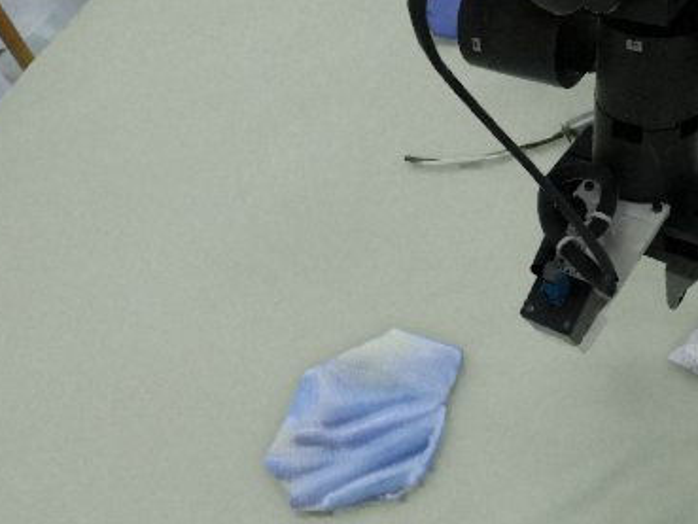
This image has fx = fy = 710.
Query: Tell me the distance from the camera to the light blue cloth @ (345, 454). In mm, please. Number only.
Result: 494
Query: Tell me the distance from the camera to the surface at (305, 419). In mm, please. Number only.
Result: 510
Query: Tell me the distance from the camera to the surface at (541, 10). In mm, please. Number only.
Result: 340
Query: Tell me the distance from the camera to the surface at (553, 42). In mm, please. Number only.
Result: 339
